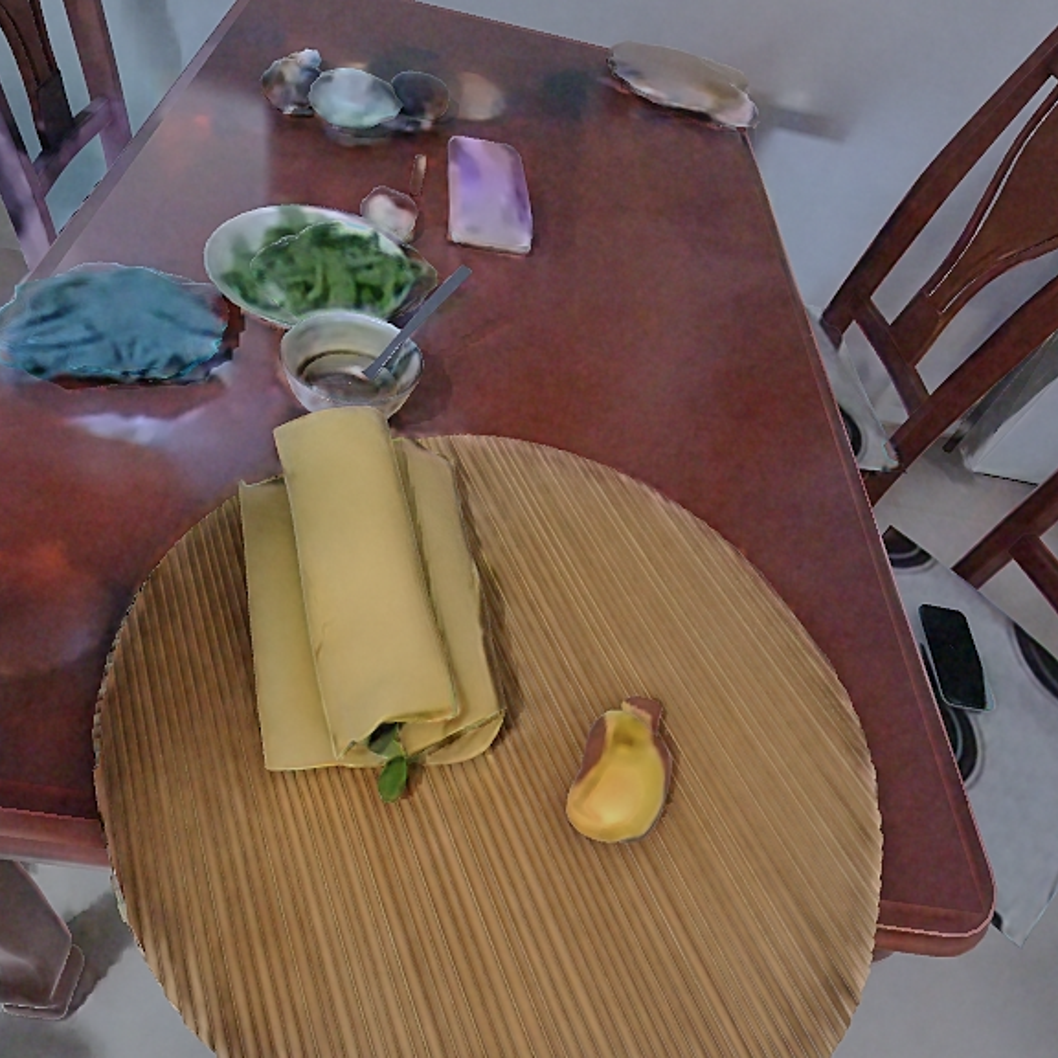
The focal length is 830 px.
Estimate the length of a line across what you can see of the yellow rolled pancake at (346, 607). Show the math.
Physical size ≈ 14.6 cm
Edges: (250, 620), (482, 589)
Apparent size = √((482 - 250)² + (620 - 589)²) = 234 px
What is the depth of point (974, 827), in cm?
55.7
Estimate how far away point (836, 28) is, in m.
1.446
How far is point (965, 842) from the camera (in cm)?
54.9
